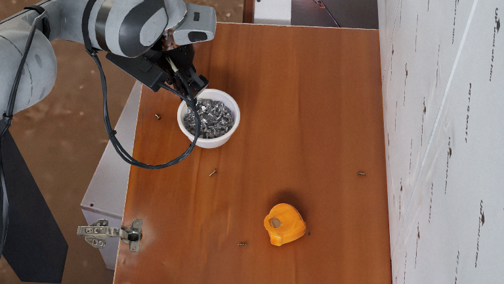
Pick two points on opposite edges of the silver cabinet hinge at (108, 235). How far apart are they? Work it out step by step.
Physical size ≈ 10.8 cm
Endpoints: (78, 235), (140, 235)
Apparent size = 140 − 78 = 62 px
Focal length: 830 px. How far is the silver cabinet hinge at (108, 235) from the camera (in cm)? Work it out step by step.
Distance from the camera = focal length × physical size / apparent size = 830 × 10.8 / 62 = 144.6 cm
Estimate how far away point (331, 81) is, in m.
1.653
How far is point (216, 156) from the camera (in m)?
1.564
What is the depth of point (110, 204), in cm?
200.1
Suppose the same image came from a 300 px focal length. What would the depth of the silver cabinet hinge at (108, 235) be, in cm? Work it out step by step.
Distance from the camera = focal length × physical size / apparent size = 300 × 10.8 / 62 = 52.3 cm
